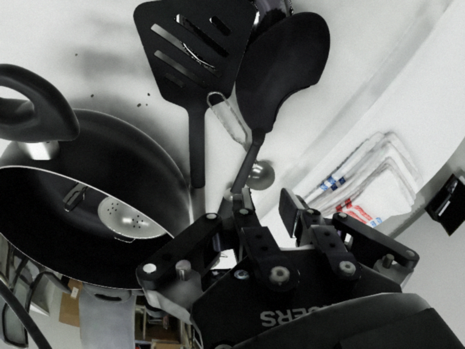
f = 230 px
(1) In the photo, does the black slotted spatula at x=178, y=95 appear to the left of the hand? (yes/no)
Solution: Yes
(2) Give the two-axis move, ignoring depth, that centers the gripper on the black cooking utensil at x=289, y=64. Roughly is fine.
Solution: 3 cm right; 11 cm up
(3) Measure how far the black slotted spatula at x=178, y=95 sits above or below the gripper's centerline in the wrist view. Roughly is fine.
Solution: 8 cm up
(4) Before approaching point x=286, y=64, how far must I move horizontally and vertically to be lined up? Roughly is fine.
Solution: 2 cm right; 11 cm up
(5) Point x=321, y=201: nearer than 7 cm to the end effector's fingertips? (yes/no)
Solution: No
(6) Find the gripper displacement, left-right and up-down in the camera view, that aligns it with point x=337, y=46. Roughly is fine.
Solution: 8 cm right; 13 cm up
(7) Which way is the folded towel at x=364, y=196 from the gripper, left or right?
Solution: Right
